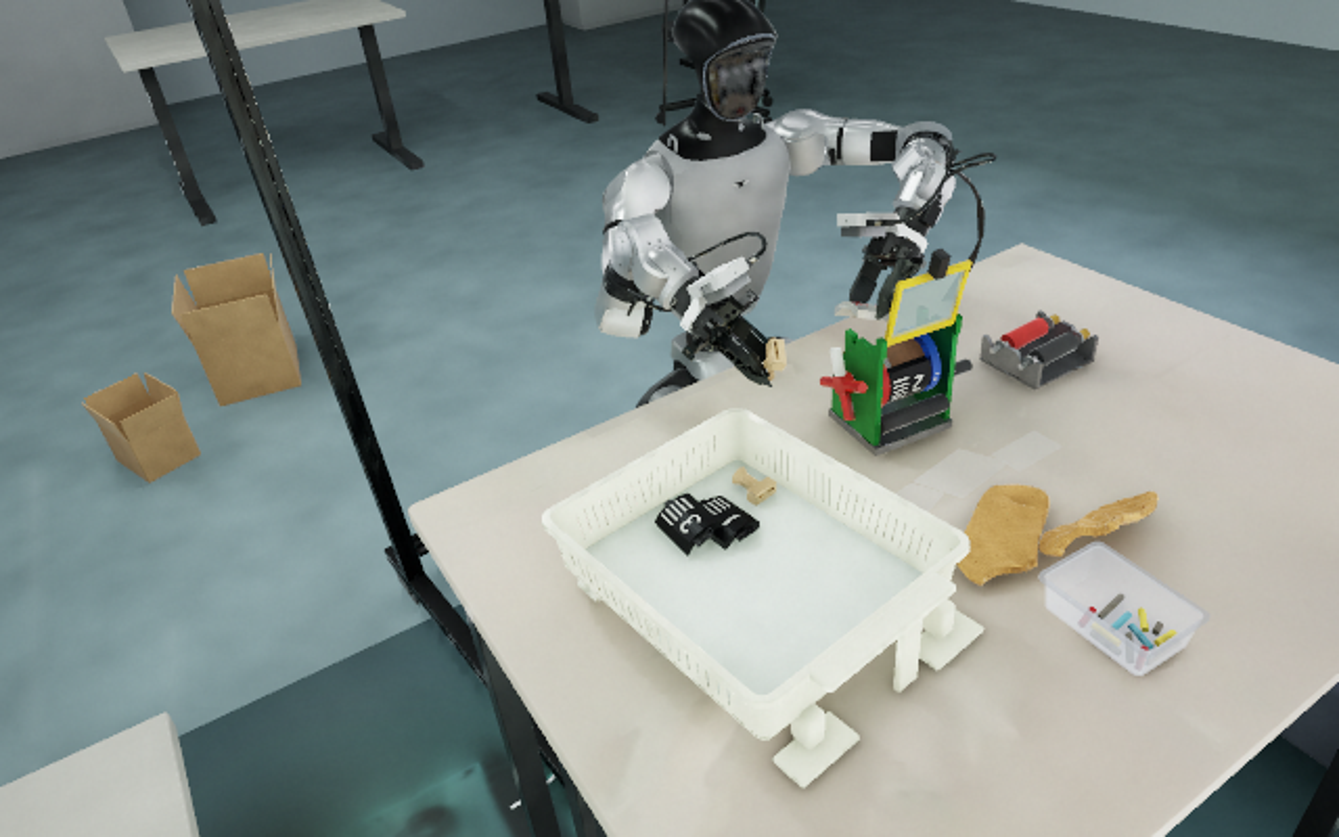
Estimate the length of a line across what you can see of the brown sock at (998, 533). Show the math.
True size ≈ 7.4 cm
Edge pixels: (966, 527), (1037, 542)
Apparent size = √((1037 - 966)² + (542 - 527)²) = 73 px
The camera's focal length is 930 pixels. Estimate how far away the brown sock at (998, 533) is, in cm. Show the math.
Depth = focal length · true size / apparent size = 930 · 7.4 / 73 = 94.3 cm
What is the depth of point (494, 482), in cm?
118.8
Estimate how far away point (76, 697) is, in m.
1.987
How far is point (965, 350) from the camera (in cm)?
135.4
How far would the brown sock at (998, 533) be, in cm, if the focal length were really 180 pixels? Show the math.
Depth = focal length · true size / apparent size = 180 · 7.4 / 73 = 18.2 cm
